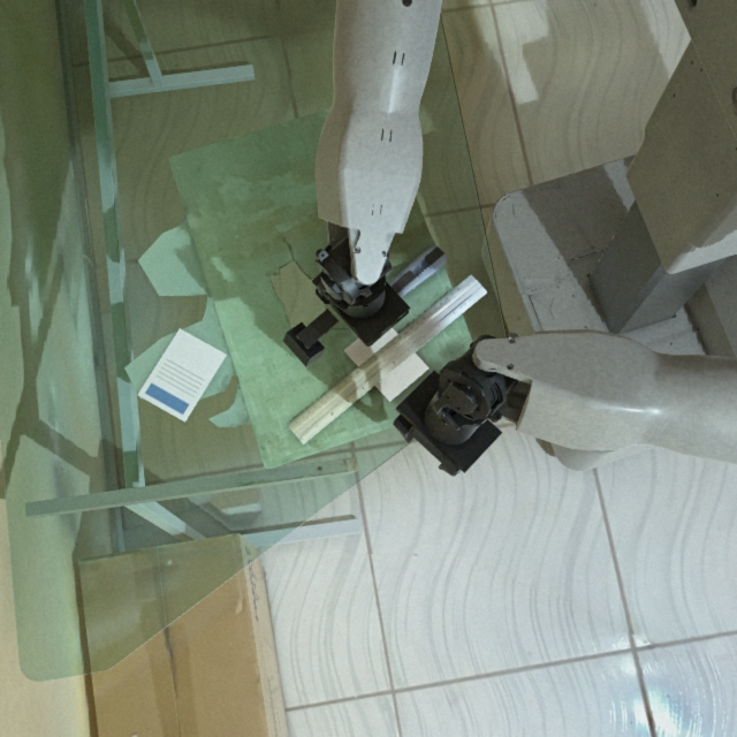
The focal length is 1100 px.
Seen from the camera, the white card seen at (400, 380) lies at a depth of 1.38 metres.
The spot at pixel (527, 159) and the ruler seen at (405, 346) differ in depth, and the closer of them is the ruler seen at (405, 346).
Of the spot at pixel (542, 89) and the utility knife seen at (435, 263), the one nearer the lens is the utility knife seen at (435, 263).
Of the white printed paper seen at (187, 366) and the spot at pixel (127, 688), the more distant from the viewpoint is the spot at pixel (127, 688).
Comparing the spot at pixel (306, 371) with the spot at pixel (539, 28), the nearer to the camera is the spot at pixel (306, 371).
